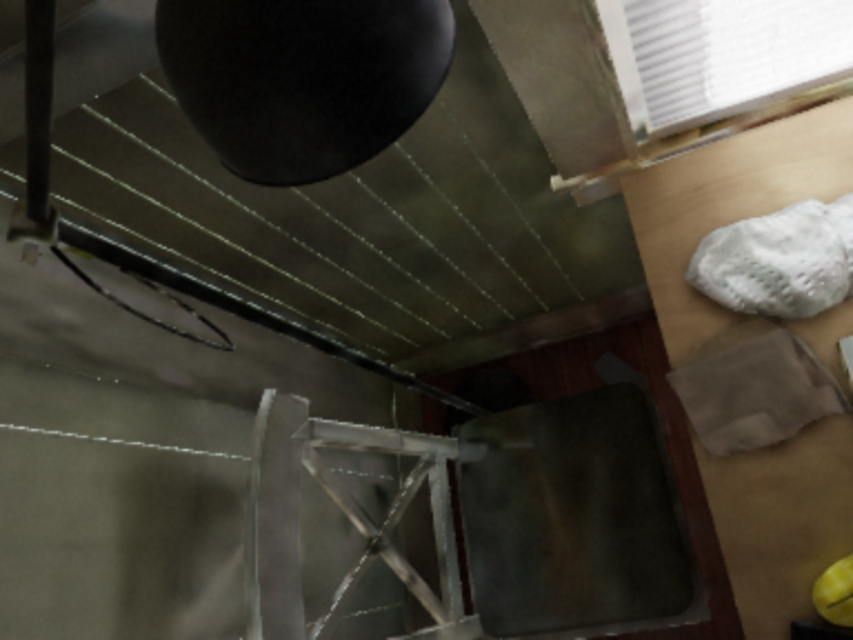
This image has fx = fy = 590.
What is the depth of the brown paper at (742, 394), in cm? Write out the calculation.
Physical size ≈ 18.0 cm
Edge pixels: (691, 424), (817, 353)
Apparent size = sqrt((817 - 691)^2 + (424 - 353)^2) = 145 px
Distance = focal length * physical size / apparent size = 590 * 18.0 / 145 = 73.2 cm
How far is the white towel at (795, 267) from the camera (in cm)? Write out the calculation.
Physical size ≈ 14.2 cm
Edge pixels: (777, 212), (811, 315)
Apparent size = sqrt((811 - 777)^2 + (315 - 212)^2) = 108 px
Distance = focal length * physical size / apparent size = 590 * 14.2 / 108 = 77.6 cm
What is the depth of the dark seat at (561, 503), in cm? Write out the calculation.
Physical size ≈ 39.0 cm
Edge pixels: (536, 402), (592, 626)
Apparent size = sqrt((592 - 536)^2 + (626 - 402)^2) = 231 px
Distance = focal length * physical size / apparent size = 590 * 39.0 / 231 = 99.6 cm
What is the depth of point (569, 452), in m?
1.075
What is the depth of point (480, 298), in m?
1.420
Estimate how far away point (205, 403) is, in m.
1.043
